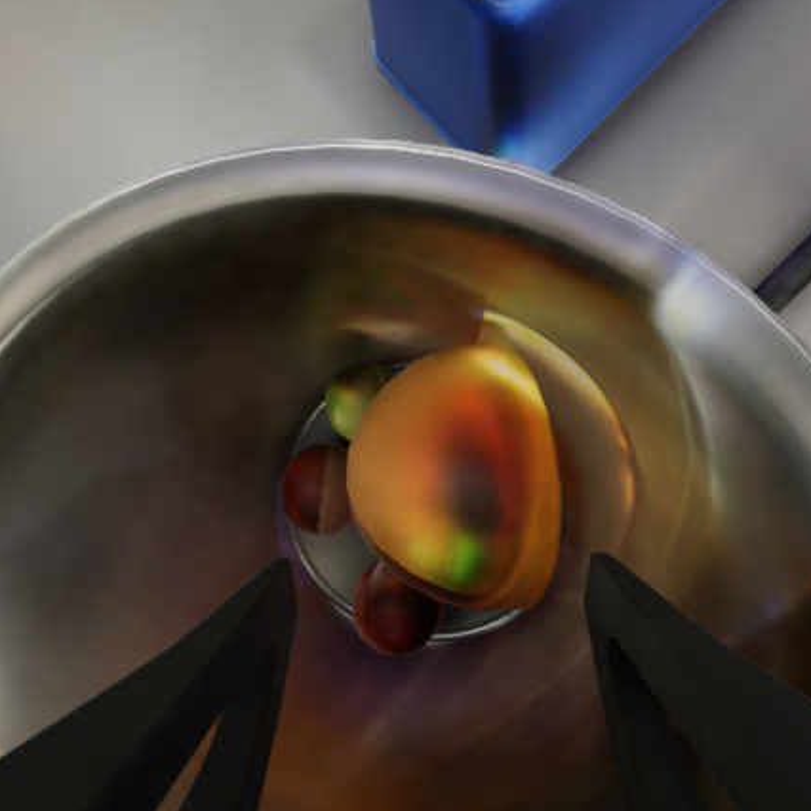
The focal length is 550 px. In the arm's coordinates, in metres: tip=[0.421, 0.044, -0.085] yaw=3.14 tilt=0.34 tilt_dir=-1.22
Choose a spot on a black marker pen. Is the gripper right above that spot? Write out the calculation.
Black marker pen: pixel (781, 292)
Spot straight below the gripper: (446, 548)
Gap right in the picture: about 0.091 m
Gap up in the picture: about 0.058 m
Picture right, in the arm's axes = (cos(yaw), sin(yaw)) = (cos(3.14), sin(3.14)) = (-1.000, 0.002)
Picture up, in the arm's axes = (-sin(yaw), cos(yaw)) = (-0.002, -1.000)
Move = gap right * picture right + gap up * picture up = 0.091 * (-1.000, 0.002) + 0.058 * (-0.002, -1.000) = (-0.091, -0.058) m
New position = tip + move = (0.421, 0.044) + (-0.091, -0.058) = (0.330, -0.014) m
Distance to move = sqrt((-0.091)^2 + (-0.058)^2) = 0.108 m
Lined up (within 0.02 m)? 0.108 >= 0.02, so no
